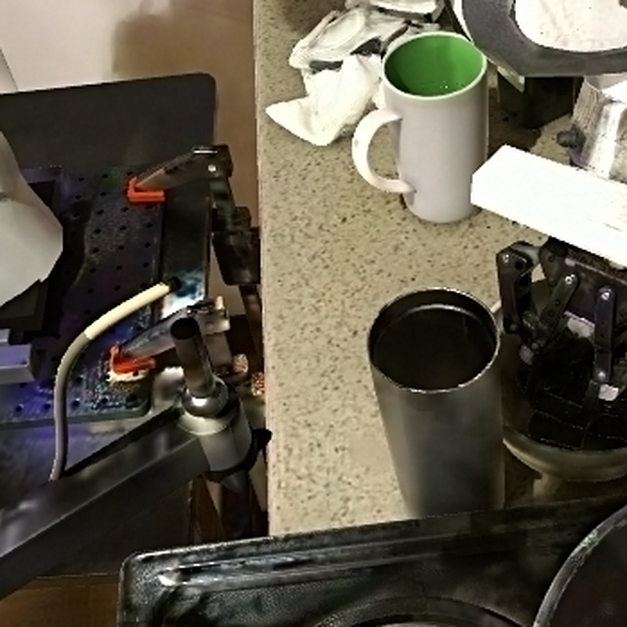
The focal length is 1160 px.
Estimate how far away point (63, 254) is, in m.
1.119
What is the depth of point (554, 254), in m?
0.752
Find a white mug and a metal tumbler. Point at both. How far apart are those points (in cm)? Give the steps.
White mug: pixel (415, 114), depth ≈ 90.9 cm
Metal tumbler: pixel (459, 388), depth ≈ 66.4 cm
Offset in the image plane ≈ 19.4 cm
Depth offset = 90.9 - 66.4 = 24.5 cm
Distance = sqrt(offset in the image plane^2 + depth offset^2) = sqrt(19.4^2 + 24.5^2) = 31.3 cm
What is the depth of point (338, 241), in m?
1.014
